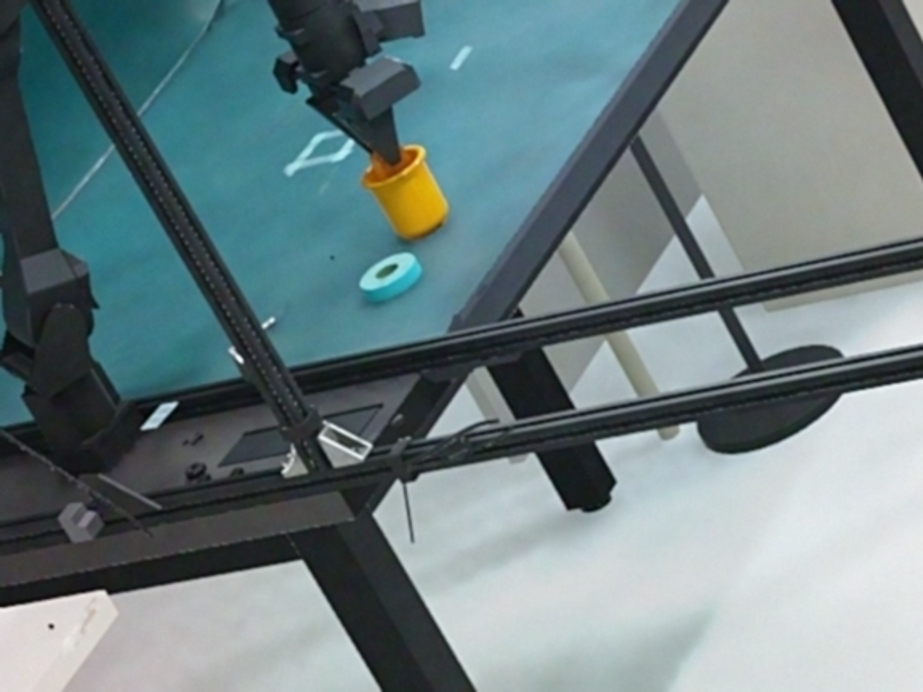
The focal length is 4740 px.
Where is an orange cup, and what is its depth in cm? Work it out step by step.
Location: (412, 201)
Edge pixels: (383, 210), (433, 181)
Size in pixels = √((433 - 383)² + (210 - 181)²) = 58 px
Real size ≈ 4.9 cm
Distance from the camera = focal length · real size / size in pixels = 4740 · 4.9 / 58 = 400.4 cm
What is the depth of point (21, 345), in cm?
391.3
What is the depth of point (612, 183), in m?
5.55
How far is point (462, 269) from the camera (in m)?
3.90
